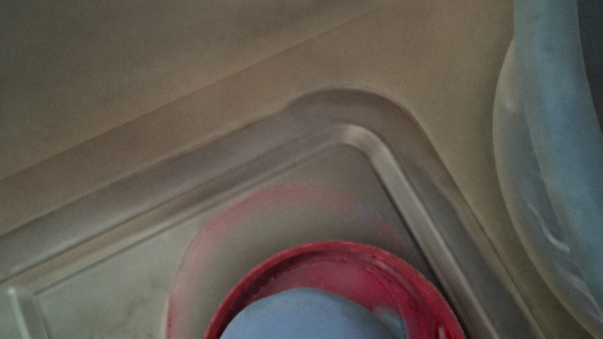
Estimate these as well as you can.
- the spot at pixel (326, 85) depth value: 6.2 inches
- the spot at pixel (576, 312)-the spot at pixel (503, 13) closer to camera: The spot at pixel (576, 312)
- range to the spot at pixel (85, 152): 5.9 inches
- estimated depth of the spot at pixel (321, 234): 5.8 inches
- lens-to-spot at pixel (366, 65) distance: 6.3 inches
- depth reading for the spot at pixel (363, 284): 5.5 inches
